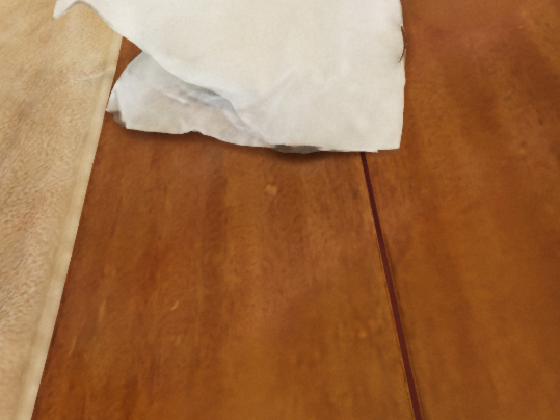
Seen from the camera, which is farther off, point column 99, row 60 or point column 58, row 368?
Point column 99, row 60.
depth from camera for the white cloth seen at column 239, row 83
(in centimeters) A rough figure will do.
Around 36 centimetres.
whether point column 159, row 83 is farther from the viewer than point column 331, row 206
(Y/N)
Y.
I want to know how far point column 145, row 49 is from the camera. (in centimeters) A rough figure will do.
Around 37 centimetres.
